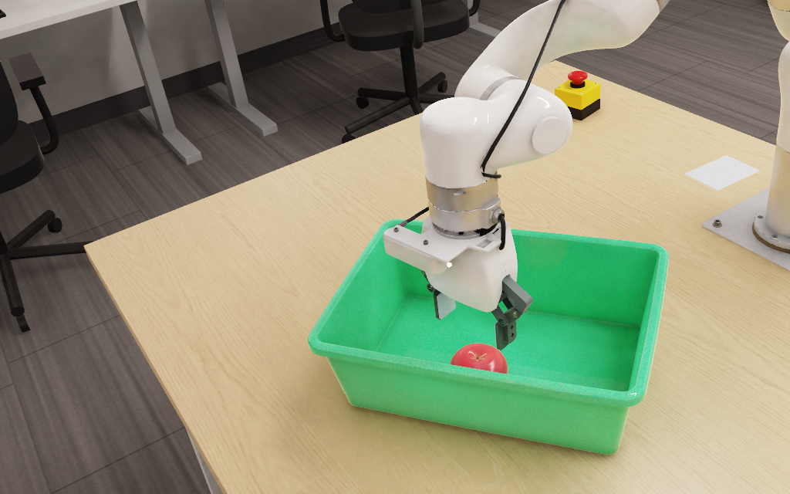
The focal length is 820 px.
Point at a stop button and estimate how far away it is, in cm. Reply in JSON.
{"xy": [581, 92], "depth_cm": 165.3}
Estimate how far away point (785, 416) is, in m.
0.987
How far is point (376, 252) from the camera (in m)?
1.175
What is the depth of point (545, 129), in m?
0.839
